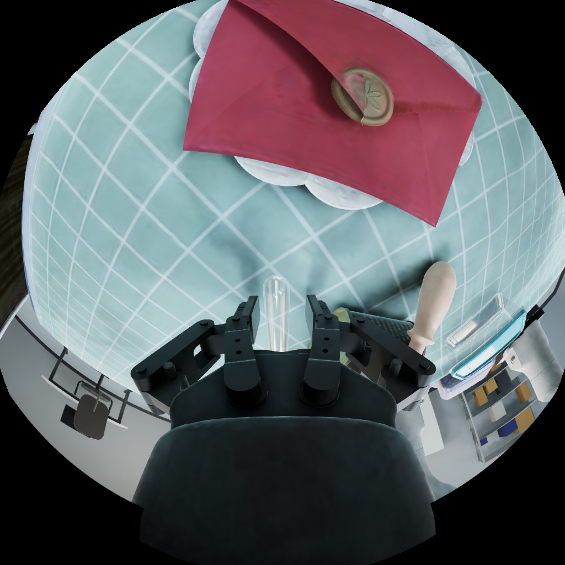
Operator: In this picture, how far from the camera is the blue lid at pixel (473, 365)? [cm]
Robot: 19 centimeters.
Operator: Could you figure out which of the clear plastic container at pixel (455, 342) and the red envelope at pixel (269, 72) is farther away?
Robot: The clear plastic container.
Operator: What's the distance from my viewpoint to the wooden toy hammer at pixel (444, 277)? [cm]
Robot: 13 centimeters.
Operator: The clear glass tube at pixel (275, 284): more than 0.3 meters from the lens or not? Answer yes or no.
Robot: No.
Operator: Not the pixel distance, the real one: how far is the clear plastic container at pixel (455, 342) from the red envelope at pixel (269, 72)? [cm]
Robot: 34 centimeters.
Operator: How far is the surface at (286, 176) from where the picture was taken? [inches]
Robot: 4 inches.
